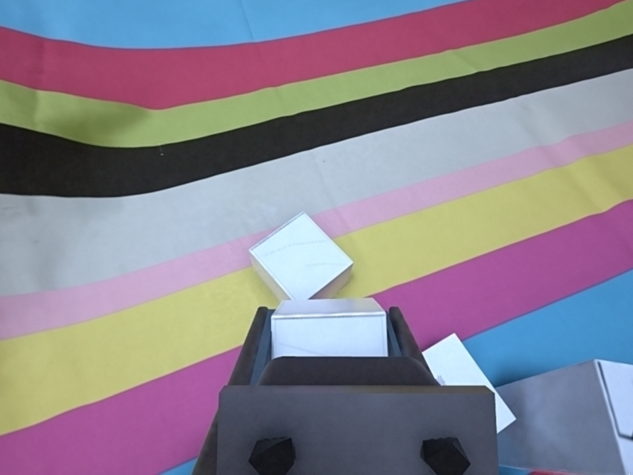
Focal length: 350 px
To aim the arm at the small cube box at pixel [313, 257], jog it 0.6 cm to the left and 0.3 cm up.
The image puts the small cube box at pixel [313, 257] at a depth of 19.1 cm.
